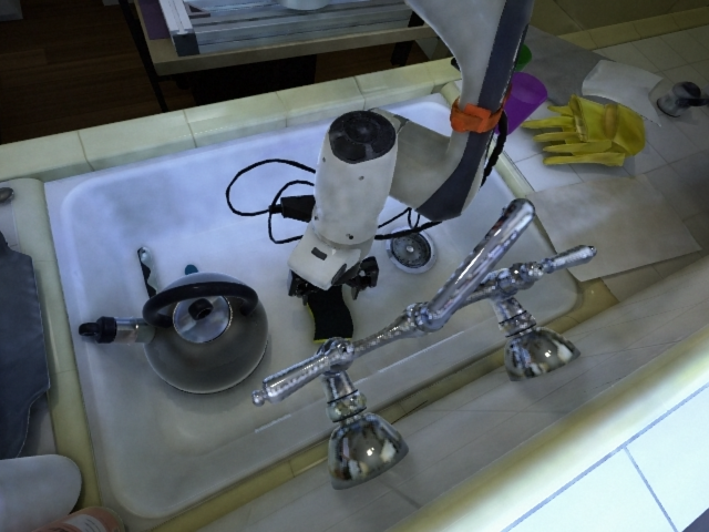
[request] Compared with the faucet spout located at (453, 292), is point (561, 292) closer to the camera? (yes/no)
[reply] No
[request] Compared with the yellow rubber gloves located at (605, 141), is the steel kettle located at (203, 359) closer to the camera? (yes/no)
[reply] Yes
[request] Compared with the flat rectangular sheet located at (635, 232), is the faucet lever located at (338, 351) closer to the camera? (yes/no)
[reply] Yes
